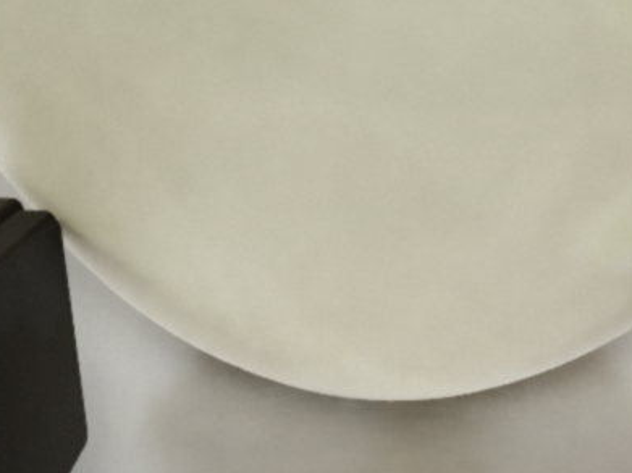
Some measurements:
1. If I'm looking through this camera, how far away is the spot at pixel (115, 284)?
8.0cm
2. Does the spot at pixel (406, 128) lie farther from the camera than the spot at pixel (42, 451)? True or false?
False
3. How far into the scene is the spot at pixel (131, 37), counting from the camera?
3.9cm
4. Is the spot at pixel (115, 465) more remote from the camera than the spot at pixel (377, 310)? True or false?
True
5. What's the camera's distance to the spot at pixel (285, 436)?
9.1cm
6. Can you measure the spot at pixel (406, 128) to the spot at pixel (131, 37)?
1.3cm
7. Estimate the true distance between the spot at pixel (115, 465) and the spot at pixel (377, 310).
4.1cm
